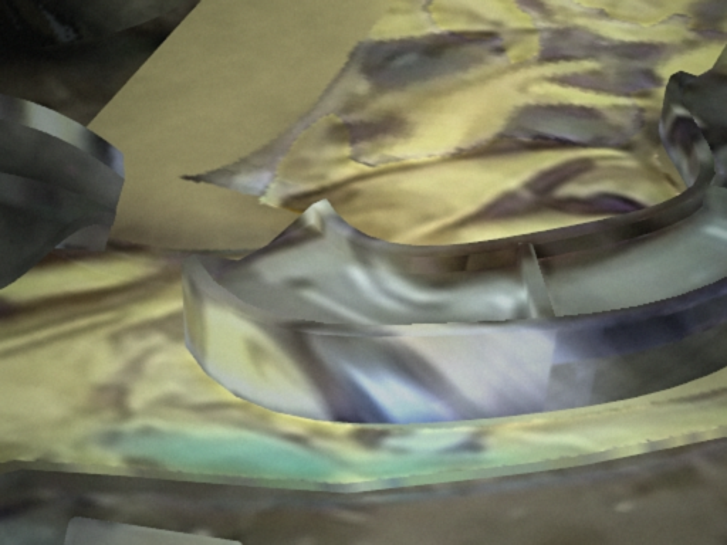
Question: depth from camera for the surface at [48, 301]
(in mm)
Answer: 527

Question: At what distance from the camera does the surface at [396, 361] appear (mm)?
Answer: 486

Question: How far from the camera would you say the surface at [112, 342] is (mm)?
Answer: 517

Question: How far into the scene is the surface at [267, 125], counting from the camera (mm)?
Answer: 584

